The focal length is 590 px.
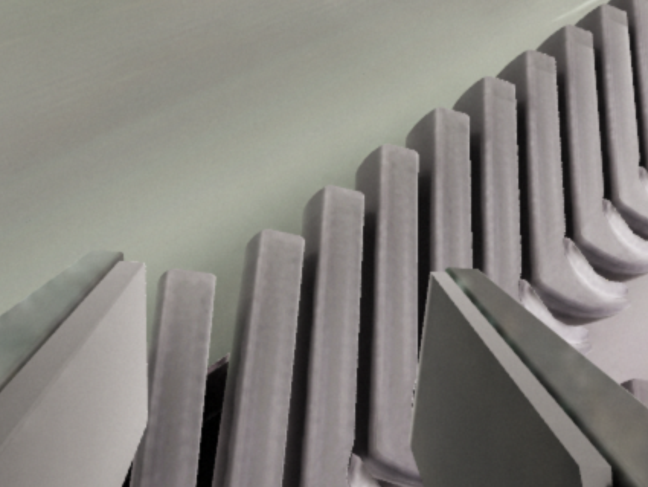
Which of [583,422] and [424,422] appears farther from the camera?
[424,422]

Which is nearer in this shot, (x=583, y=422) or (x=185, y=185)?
(x=583, y=422)

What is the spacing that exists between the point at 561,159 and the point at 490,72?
24.0cm

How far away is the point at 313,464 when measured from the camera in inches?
5.39

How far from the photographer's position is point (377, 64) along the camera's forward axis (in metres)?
0.40

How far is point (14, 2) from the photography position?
1.130 ft

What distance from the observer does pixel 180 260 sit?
0.975 ft

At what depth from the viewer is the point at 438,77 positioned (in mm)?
413

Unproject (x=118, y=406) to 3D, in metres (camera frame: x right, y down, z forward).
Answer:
(-0.022, 0.017, 0.061)

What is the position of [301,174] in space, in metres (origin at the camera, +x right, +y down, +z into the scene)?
(-0.014, -0.040, 0.343)

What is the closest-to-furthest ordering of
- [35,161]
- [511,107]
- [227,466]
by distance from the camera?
[227,466], [511,107], [35,161]

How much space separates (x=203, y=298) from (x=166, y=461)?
3.8 centimetres

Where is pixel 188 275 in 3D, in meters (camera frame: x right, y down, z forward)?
(-0.033, 0.008, 0.143)

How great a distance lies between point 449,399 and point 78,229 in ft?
0.87

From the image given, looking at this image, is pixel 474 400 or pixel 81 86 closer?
pixel 474 400

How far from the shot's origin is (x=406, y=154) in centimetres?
18.0

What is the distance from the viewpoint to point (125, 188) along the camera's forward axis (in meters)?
0.31

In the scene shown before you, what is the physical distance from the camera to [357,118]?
375mm

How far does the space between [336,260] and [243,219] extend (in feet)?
0.55

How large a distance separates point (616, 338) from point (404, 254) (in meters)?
0.10

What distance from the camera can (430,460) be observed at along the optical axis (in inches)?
2.70

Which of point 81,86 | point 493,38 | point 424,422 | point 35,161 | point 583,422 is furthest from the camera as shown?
point 493,38

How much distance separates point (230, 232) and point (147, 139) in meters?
0.07
